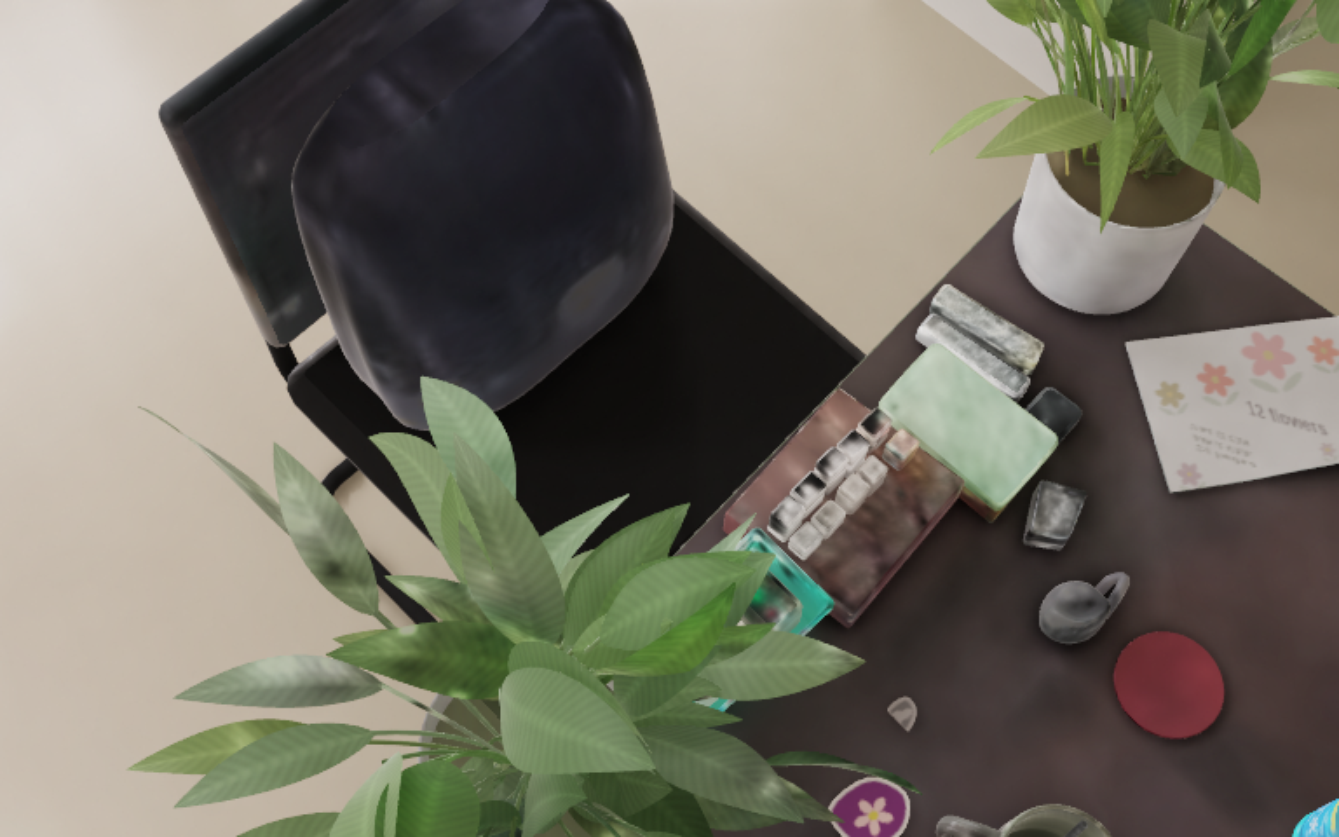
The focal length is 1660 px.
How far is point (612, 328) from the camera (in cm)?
179.1
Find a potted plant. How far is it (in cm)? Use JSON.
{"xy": [1142, 135], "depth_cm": 138.8}
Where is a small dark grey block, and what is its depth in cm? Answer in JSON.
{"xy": [1060, 503], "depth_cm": 141.0}
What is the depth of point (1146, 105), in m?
1.337
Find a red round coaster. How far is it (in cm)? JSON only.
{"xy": [1181, 700], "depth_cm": 136.9}
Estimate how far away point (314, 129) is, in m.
1.463
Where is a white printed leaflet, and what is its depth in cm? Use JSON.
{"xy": [1228, 421], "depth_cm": 147.8}
